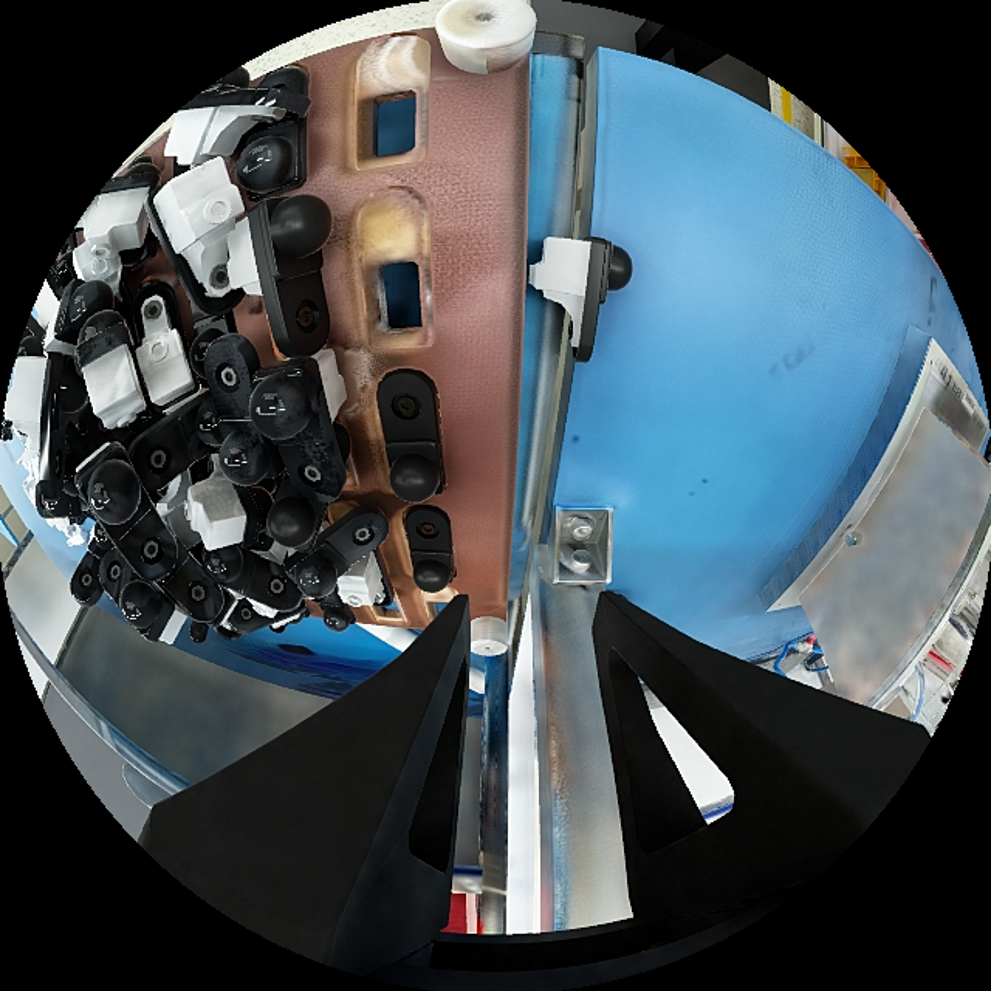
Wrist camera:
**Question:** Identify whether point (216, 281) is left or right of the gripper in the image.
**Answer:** left

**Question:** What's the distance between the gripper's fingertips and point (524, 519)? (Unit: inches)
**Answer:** 5.2

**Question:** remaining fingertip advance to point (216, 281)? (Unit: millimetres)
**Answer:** 25

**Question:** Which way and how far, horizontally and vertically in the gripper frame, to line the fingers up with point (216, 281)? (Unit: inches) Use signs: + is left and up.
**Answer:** [3.9, 3.8]

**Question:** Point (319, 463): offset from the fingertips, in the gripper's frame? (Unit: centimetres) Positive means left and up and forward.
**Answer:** [6.9, 2.8, 3.7]

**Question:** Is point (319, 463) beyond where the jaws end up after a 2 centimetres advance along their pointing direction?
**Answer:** Yes

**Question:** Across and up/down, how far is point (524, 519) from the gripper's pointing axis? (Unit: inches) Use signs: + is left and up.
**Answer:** [-0.3, -1.5]

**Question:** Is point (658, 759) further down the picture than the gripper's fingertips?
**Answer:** Yes

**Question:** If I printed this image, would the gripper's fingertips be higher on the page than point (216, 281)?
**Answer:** No

